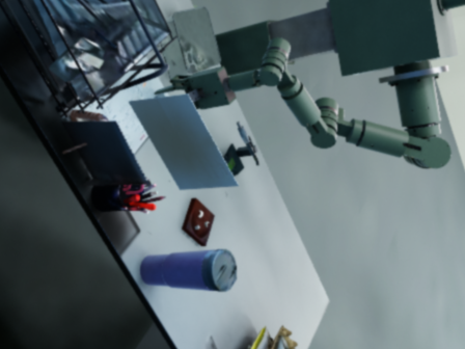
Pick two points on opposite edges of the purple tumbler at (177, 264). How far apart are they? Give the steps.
Actual span: about 8.7 cm
Opposite edges: (177, 252), (177, 288)
Apparent span = 288 - 252 = 36 px
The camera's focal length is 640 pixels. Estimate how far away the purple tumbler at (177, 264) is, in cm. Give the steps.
Distance = focal length * actual span / apparent span = 640 * 8.7 / 36 = 154.7 cm
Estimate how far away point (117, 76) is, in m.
1.431
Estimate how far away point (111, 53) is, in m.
1.425
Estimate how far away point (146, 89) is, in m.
1.759
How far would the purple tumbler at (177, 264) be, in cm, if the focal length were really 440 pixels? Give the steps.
Distance = focal length * actual span / apparent span = 440 * 8.7 / 36 = 106.3 cm
